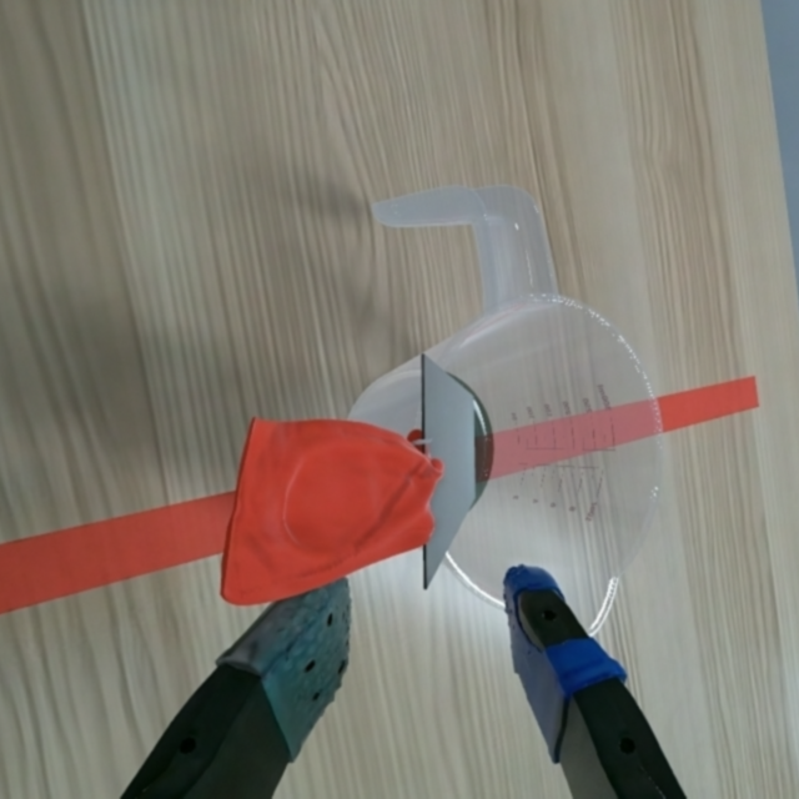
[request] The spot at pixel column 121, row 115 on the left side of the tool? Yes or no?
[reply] yes
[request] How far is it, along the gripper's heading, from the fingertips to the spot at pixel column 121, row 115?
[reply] 0.138 m
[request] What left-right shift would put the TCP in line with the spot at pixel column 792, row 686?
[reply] right 0.210 m
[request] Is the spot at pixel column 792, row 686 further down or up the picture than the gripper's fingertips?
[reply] down
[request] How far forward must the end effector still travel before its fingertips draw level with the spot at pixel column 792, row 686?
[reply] 0.088 m
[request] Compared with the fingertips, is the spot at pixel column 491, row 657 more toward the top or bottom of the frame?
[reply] bottom
